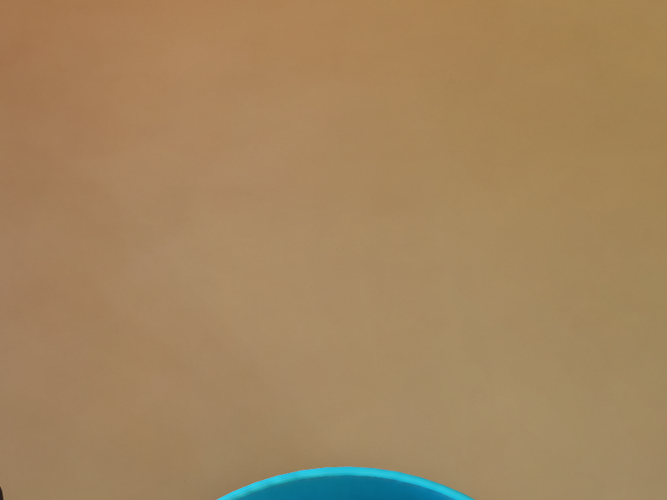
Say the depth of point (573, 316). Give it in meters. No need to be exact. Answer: approx. 0.22 m
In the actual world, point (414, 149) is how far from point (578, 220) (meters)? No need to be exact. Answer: approx. 0.04 m
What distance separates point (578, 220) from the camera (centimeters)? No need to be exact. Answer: approx. 23 cm
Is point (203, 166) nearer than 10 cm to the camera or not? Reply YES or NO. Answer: NO
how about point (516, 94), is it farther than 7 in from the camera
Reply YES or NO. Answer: YES
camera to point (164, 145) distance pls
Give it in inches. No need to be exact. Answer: approx. 9 in
